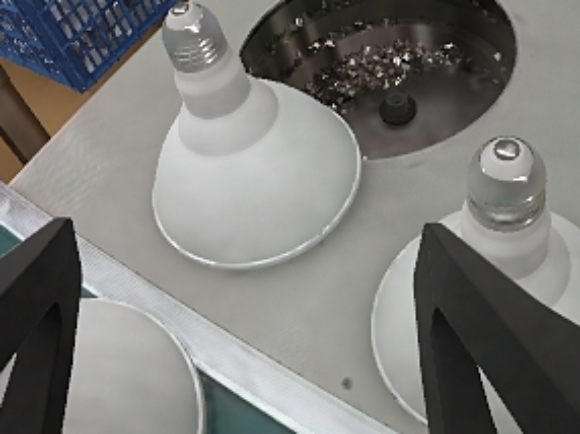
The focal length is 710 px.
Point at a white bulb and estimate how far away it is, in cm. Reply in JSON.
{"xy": [224, 161], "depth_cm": 33.9}
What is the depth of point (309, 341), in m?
0.324
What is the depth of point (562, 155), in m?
0.351
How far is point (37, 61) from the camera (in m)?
1.762
